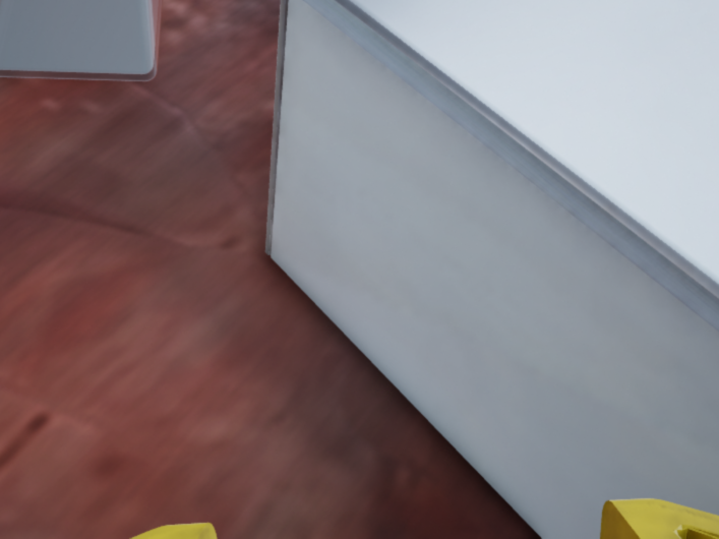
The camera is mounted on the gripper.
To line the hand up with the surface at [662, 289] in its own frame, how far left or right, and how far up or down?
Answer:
right 0.056 m, then down 0.019 m
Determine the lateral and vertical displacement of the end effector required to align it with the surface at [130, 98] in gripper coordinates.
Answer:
left 0.098 m, then down 0.043 m
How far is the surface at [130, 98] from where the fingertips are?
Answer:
0.300 m
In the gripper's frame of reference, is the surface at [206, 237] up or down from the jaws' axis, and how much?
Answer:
down 0.075 m
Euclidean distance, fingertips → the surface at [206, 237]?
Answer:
0.238 m
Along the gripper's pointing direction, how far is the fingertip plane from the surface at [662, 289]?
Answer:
0.087 m
